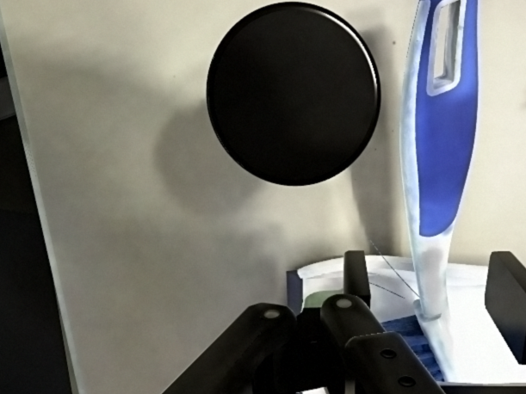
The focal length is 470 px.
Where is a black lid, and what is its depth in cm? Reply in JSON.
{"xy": [302, 122], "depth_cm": 13.5}
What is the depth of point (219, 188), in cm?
24.0
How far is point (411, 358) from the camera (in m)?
0.092
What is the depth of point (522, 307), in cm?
13.5
